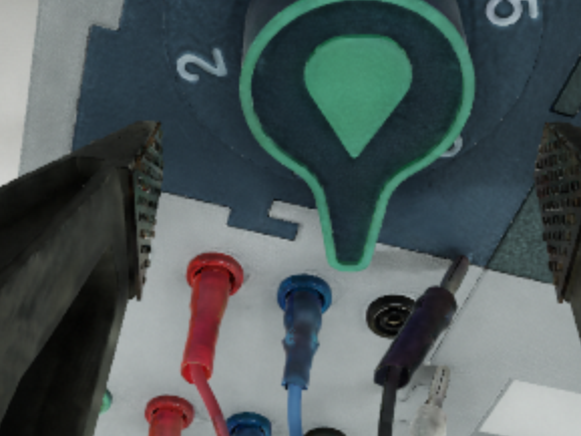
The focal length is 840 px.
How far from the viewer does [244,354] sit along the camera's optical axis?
227mm

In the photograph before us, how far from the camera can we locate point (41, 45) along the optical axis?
166mm

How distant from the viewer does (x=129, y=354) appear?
22.8 centimetres

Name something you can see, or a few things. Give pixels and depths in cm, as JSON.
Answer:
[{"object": "blue patch cable", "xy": [294, 402], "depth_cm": 18.6}]

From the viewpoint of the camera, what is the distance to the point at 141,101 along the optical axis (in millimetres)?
175

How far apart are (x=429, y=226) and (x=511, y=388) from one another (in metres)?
0.067

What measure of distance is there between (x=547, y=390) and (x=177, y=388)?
102 mm

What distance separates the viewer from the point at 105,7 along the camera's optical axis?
0.526 feet

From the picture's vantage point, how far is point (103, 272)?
4.76 inches

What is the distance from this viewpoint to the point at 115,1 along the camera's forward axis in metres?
0.159

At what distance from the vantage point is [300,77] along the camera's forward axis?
5.75 inches

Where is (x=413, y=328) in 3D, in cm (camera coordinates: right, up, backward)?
(2.6, -2.3, -17.8)

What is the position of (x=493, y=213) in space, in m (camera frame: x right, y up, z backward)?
(0.046, 0.001, -0.191)
